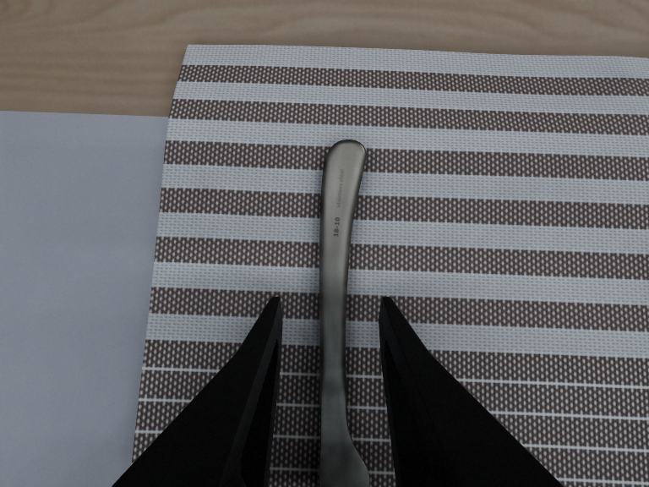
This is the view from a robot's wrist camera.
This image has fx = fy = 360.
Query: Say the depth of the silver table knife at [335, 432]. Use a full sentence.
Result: Measured from the camera, the silver table knife at [335, 432] is 15.0 cm away.
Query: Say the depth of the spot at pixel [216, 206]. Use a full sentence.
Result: Measured from the camera, the spot at pixel [216, 206] is 16.6 cm away.
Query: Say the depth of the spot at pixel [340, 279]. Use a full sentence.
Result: Measured from the camera, the spot at pixel [340, 279] is 15.6 cm away.
